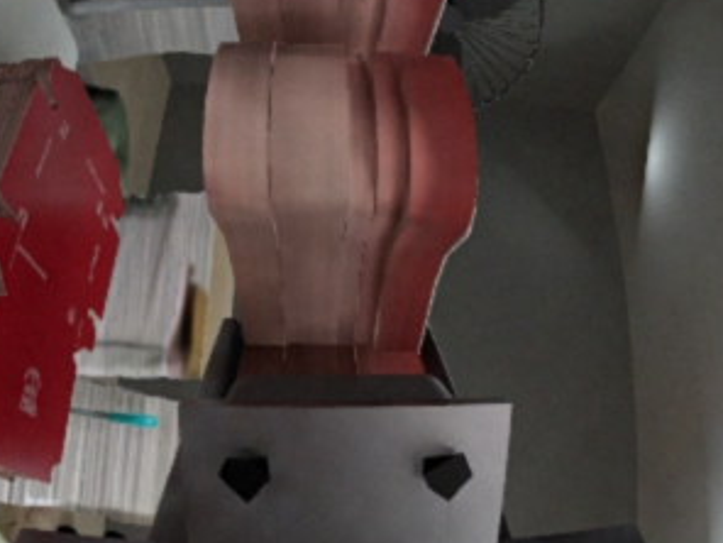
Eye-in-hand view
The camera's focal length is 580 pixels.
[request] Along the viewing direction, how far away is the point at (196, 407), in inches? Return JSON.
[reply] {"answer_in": 1.7}
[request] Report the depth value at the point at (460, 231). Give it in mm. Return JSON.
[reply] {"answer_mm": 88}
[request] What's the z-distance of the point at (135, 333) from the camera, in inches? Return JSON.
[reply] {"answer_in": 46.5}
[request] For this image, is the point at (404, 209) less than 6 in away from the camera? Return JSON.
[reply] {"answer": true}
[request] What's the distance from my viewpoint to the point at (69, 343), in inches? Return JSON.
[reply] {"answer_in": 20.7}
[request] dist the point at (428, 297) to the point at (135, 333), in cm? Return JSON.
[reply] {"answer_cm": 118.5}
